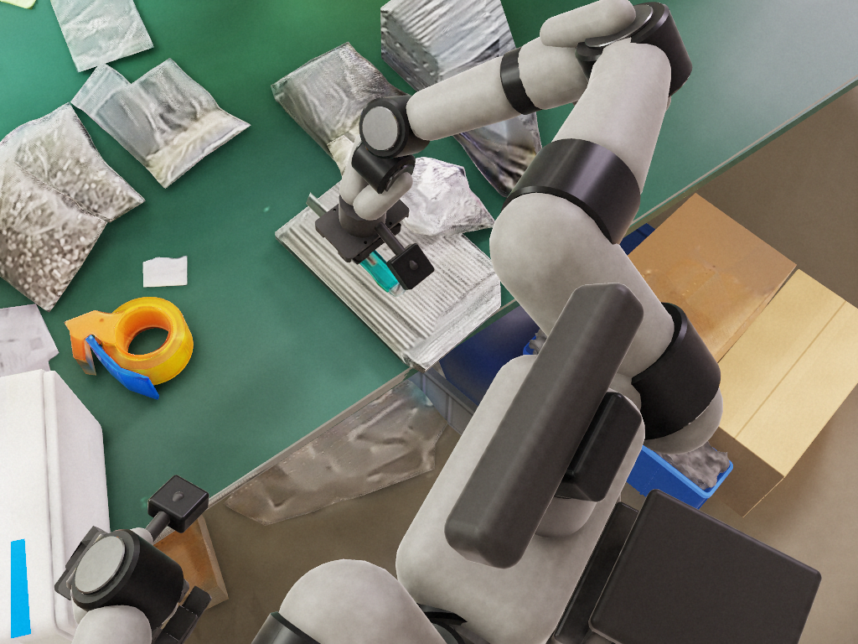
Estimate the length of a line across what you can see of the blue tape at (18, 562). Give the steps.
True span ≈ 9.6 cm
Opposite edges: (20, 539), (20, 636)
Apparent span = 636 − 539 = 97 px
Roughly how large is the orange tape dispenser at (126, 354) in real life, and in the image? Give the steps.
True span ≈ 14.6 cm
Opposite edges: (81, 367), (191, 336)
Apparent span = √((191 − 81)² + (367 − 336)²) = 114 px
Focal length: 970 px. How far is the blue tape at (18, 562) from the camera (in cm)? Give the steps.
Depth = focal length × true span / apparent span = 970 × 9.6 / 97 = 96.0 cm
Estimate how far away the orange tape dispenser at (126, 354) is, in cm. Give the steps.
Depth = focal length × true span / apparent span = 970 × 14.6 / 114 = 124.2 cm
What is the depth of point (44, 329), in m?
1.30
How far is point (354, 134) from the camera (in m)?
1.39
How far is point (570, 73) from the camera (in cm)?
89.5
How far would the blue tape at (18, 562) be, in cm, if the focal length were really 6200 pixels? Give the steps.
Depth = focal length × true span / apparent span = 6200 × 9.6 / 97 = 613.6 cm
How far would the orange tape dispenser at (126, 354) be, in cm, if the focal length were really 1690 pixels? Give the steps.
Depth = focal length × true span / apparent span = 1690 × 14.6 / 114 = 216.4 cm
